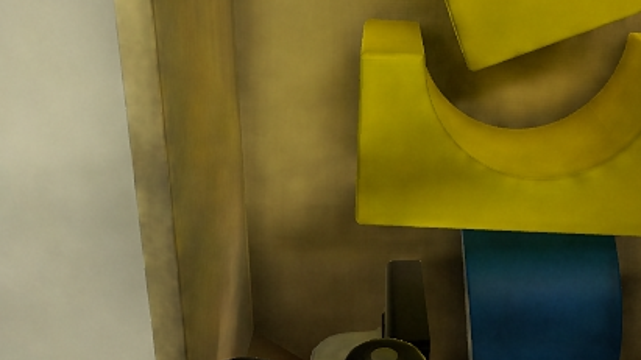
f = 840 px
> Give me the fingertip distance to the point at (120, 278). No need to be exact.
My estimate: 4 inches.
